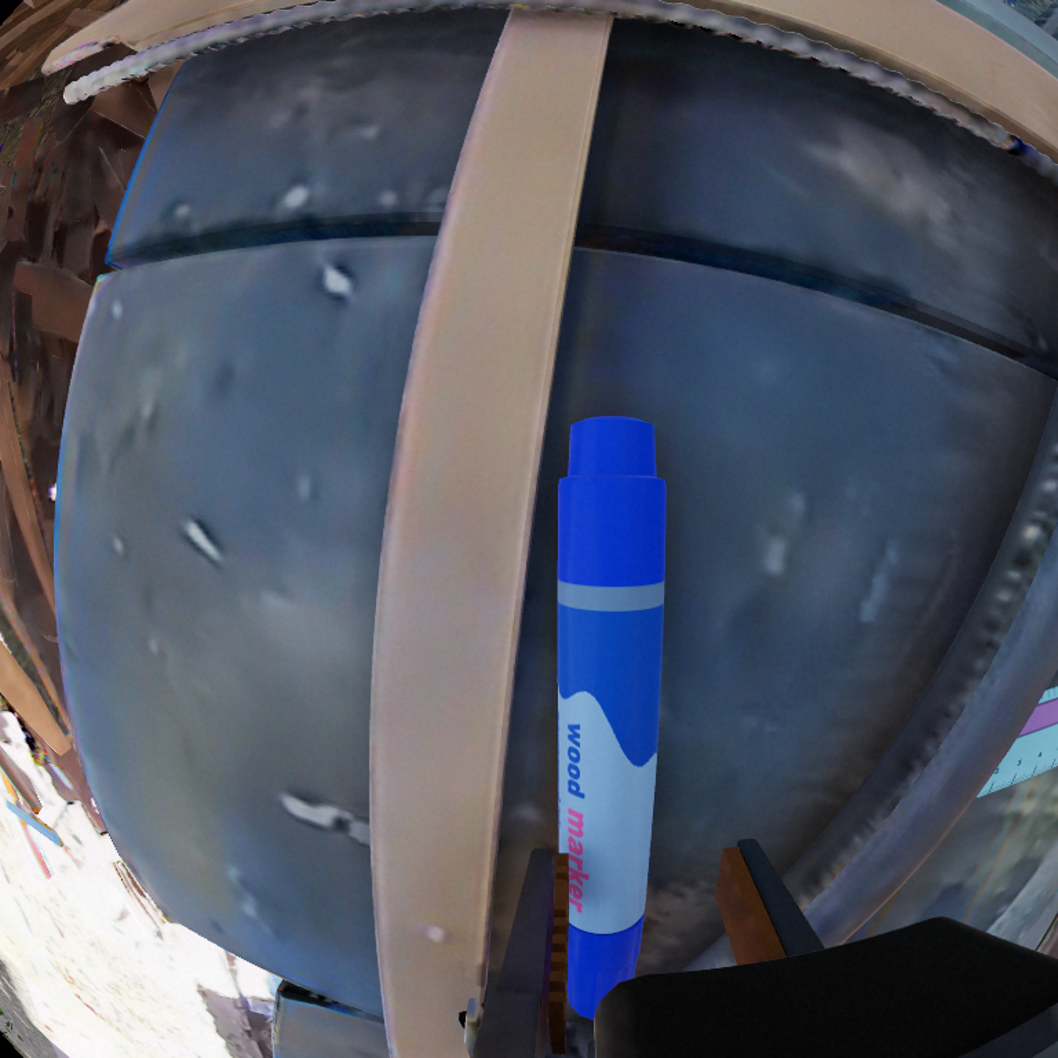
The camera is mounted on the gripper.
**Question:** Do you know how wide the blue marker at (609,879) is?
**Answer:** 0.018m

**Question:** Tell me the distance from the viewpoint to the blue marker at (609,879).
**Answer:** 0.087m

